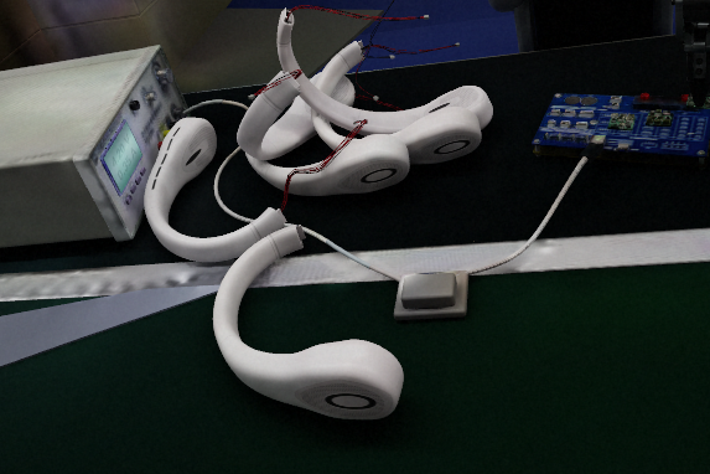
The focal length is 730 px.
**How wide is the small stacked box @ (441, 294), for grasping purposes? Reply in plain English.**
The small stacked box @ (441, 294) has a width of 1.5 in.

**Next, the distance between the white curved casing @ (172, 166) and the small stacked box @ (441, 294). Reply in plain English.**
From the white curved casing @ (172, 166) to the small stacked box @ (441, 294) it is 14.7 in.

**What would a ruler say the small stacked box @ (441, 294) is, lengthwise? Reply in plain English.**
From one end to the other, the small stacked box @ (441, 294) is roughly 2.3 in.

**What's the length of the vector from the blue test circuit board @ (643, 144) to the white cable @ (591, 154)? Reply in plain English.**
Straight-line distance, the blue test circuit board @ (643, 144) to the white cable @ (591, 154): 2.2 in.

